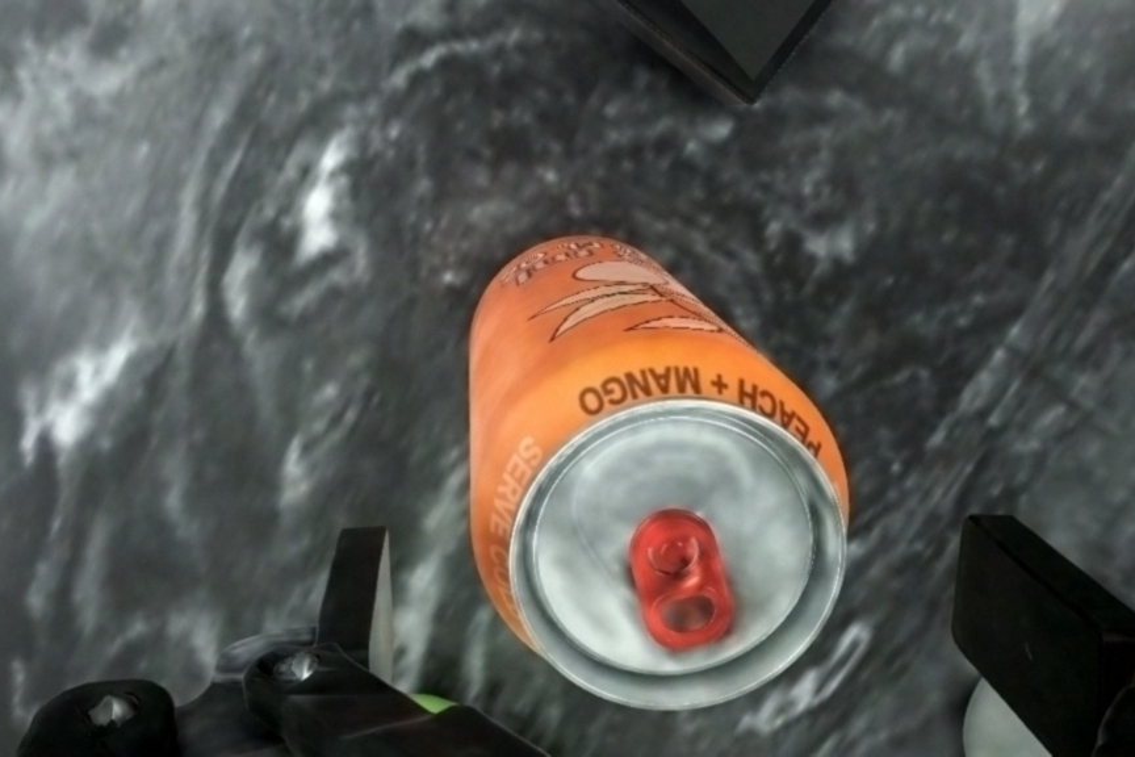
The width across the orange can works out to 0.06 meters.
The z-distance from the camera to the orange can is 0.16 meters.
